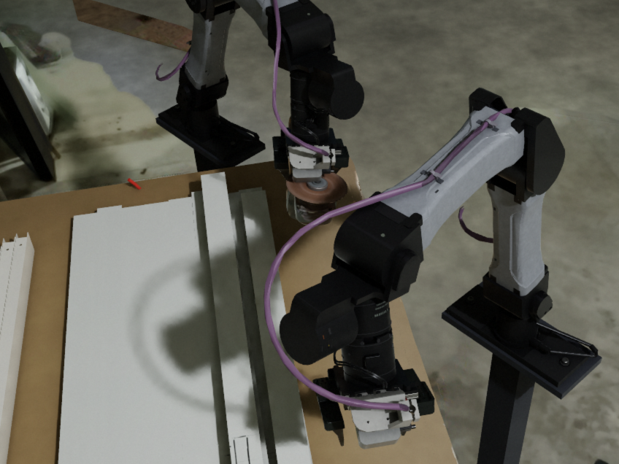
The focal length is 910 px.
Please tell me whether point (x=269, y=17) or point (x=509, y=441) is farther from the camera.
point (x=509, y=441)
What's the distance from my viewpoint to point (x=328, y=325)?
roughly 0.90 metres
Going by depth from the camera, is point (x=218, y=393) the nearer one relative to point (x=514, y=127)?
no
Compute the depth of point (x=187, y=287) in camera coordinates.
roughly 1.44 metres
